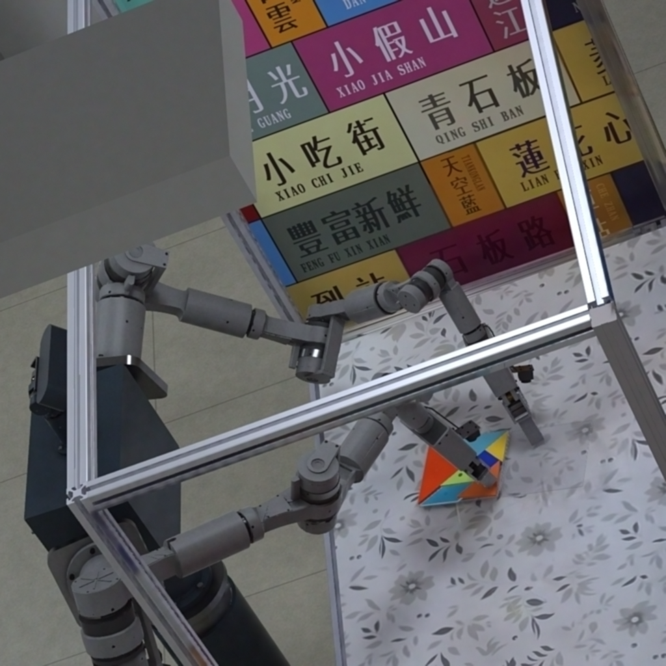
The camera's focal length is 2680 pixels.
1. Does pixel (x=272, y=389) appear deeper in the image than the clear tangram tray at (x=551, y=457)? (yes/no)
yes
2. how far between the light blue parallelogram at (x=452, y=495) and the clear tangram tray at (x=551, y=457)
18 cm
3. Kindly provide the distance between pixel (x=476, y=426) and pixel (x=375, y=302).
27 cm
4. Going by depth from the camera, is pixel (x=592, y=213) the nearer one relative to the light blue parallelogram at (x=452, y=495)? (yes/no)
yes
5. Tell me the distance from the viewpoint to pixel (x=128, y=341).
433 cm
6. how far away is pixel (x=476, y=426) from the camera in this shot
433 cm
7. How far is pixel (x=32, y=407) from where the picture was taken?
403 cm
